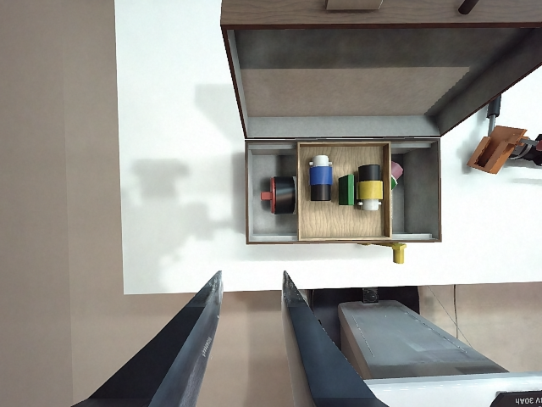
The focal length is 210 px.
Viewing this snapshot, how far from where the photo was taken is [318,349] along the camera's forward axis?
0.207 ft

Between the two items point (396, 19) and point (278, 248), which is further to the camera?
point (278, 248)

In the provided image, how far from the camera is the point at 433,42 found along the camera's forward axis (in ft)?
0.643

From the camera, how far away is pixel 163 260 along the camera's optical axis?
37.0cm

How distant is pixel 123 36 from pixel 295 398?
0.548 m

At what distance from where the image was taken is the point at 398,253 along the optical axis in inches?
11.26

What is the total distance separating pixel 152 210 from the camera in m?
0.370

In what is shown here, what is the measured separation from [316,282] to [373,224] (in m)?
0.149

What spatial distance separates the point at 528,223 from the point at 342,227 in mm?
369

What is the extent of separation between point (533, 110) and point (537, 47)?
1.007ft

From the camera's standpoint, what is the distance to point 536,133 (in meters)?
0.373

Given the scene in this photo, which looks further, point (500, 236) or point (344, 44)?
point (500, 236)

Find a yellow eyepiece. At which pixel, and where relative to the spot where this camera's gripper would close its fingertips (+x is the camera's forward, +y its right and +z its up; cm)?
[368, 185], offset (16.5, 13.9, 6.3)

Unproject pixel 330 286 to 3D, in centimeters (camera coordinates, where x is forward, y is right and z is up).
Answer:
(37.2, 10.8, -14.9)

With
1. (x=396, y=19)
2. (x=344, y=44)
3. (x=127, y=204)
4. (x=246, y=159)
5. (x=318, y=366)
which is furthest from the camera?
(x=127, y=204)

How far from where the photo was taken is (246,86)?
0.795ft

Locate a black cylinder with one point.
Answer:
(268,195)

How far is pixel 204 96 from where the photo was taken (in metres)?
0.371

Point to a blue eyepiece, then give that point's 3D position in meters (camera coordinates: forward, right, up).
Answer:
(318, 175), at (0.271, 0.063, 0.037)

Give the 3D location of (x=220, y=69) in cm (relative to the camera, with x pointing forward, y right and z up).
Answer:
(37.1, -9.1, 24.2)
